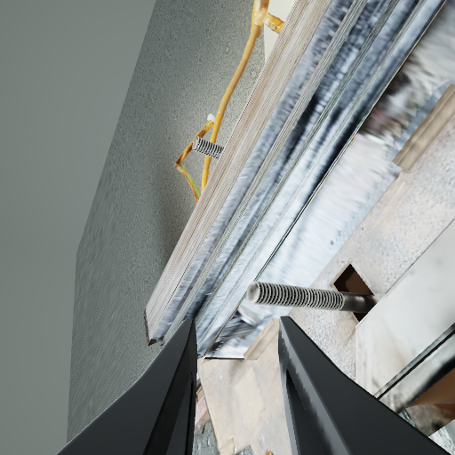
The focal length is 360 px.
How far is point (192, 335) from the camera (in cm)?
9.7
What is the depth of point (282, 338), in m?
0.101
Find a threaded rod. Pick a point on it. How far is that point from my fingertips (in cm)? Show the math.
Where the fingertips would meet: at (237, 333), depth ≈ 10.8 cm
Threaded rod: at (293, 299), depth ≈ 19.0 cm
Ahead = object depth − fingertip depth = 19.0 − 10.8 = 8.2 cm
Right of the fingertips ≈ 3.2 cm
Down from the fingertips ≈ 0.6 cm
Total distance = √(ahead² + right² + down²) = √(8.2² + 3.2² + 0.6²) = 8.8 cm
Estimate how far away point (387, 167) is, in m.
0.212
